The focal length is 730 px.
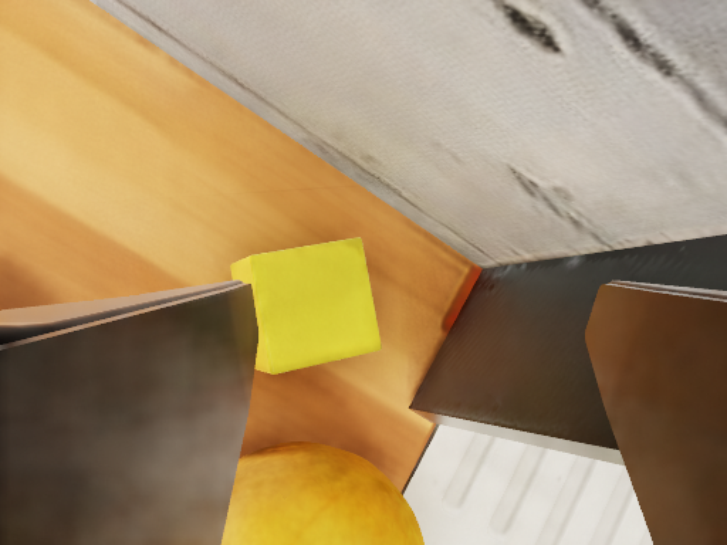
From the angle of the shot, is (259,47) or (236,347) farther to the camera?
(259,47)

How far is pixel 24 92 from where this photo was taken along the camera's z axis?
0.188 meters

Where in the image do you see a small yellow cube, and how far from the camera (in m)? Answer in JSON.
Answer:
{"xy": [318, 293], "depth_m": 0.182}

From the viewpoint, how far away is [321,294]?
0.597 ft

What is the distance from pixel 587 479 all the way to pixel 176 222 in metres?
0.154

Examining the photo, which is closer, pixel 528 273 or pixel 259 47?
pixel 259 47

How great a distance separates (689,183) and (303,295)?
0.091m

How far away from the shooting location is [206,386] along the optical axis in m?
0.078

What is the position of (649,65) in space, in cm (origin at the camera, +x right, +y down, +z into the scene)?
(4.3, -3.1, 11.0)

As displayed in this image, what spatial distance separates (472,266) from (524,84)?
104 millimetres

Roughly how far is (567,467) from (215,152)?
14.8 cm

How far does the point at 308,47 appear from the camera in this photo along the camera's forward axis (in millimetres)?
158

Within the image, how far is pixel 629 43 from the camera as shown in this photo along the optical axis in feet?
0.354

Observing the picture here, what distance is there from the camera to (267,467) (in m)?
0.165

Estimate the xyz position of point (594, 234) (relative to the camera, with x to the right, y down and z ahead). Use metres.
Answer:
(0.054, -0.009, 0.170)

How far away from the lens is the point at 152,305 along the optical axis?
0.062 meters

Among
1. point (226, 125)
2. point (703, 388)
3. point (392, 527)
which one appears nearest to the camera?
point (703, 388)

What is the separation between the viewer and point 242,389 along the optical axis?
9.7cm
